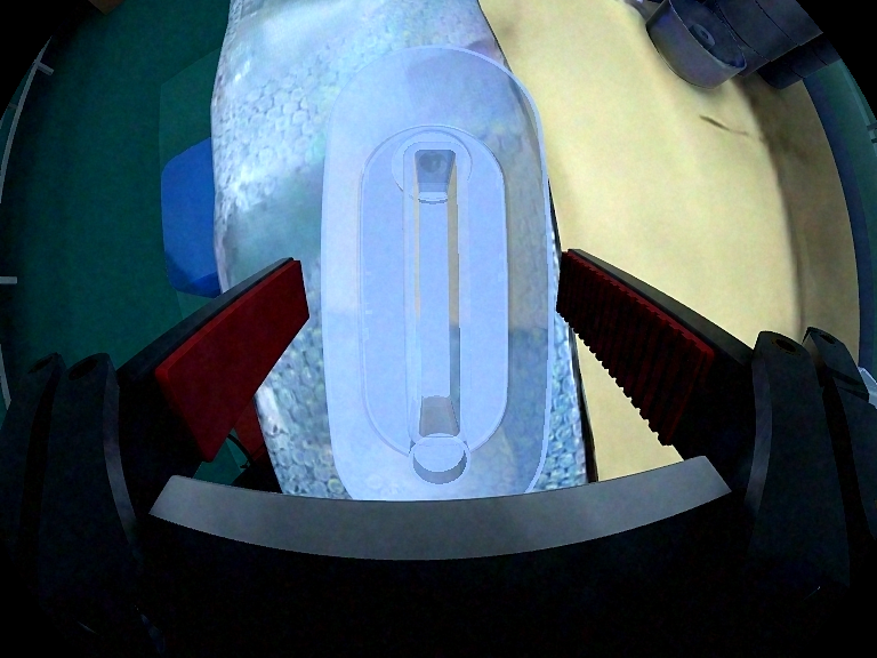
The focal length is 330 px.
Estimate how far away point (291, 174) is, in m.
0.18
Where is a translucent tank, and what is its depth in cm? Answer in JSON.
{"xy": [420, 309], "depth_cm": 14.7}
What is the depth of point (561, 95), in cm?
17.2
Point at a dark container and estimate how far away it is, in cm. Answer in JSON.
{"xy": [677, 42], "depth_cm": 14.3}
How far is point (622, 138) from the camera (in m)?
0.17
